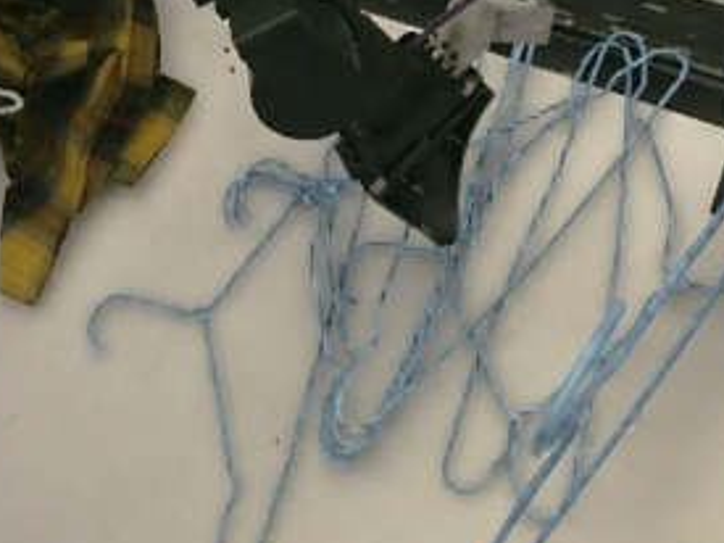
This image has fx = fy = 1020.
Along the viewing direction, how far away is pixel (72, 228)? 97.9 cm
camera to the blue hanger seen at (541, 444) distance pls 25.6 cm
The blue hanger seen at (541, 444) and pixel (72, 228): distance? 78.6 cm
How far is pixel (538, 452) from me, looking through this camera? 26.0 cm
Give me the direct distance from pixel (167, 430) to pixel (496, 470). 27.8 cm
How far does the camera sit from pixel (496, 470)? 76.0 cm
